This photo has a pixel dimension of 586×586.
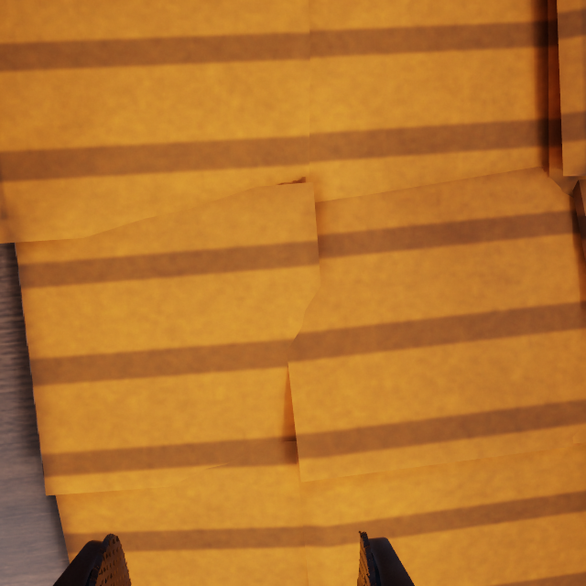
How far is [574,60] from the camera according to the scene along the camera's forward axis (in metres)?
0.169

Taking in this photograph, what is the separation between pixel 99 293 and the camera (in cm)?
17.2

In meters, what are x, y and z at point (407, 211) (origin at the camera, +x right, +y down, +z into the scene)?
(0.031, -0.022, 0.176)

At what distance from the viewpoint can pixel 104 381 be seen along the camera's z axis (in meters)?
0.174

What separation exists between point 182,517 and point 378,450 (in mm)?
59

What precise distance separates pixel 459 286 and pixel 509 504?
63 millimetres

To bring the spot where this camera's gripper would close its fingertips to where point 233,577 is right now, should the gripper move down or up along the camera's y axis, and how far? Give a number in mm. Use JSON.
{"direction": "down", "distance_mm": 39}

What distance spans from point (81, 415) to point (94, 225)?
0.052 metres

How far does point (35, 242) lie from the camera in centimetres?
17.0

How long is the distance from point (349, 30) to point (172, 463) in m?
0.124

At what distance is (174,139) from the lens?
0.543ft

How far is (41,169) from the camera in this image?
0.537ft

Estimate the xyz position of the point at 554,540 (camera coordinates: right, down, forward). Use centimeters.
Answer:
(7.5, 7.1, 18.4)

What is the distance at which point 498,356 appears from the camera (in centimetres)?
17.5

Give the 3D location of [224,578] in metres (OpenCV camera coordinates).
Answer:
(-0.020, 0.082, 0.185)

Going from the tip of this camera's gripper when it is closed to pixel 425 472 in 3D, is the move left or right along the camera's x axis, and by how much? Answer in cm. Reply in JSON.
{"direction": "right", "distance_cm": 4.4}

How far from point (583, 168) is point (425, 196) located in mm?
43

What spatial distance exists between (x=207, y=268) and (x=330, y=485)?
0.067m

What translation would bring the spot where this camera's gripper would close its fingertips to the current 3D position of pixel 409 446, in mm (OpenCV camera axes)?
(39, -2, 64)

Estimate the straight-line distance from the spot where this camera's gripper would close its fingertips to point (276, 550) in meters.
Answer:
0.080

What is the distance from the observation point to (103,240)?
17.0 cm

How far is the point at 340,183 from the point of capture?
0.570 feet
